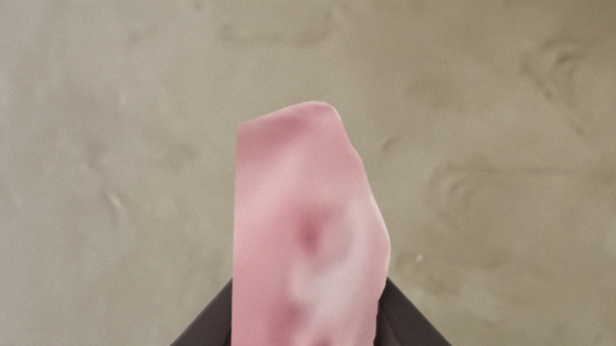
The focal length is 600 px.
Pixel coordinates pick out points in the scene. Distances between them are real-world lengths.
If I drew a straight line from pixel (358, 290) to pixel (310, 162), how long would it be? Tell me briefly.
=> Just about 22 mm.
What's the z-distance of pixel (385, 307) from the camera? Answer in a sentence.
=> Its depth is about 93 mm.
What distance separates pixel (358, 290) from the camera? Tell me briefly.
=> Roughly 91 mm.
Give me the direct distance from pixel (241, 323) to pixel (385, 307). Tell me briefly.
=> Roughly 28 mm in a straight line.
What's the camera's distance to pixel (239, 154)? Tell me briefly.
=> 85 mm from the camera.
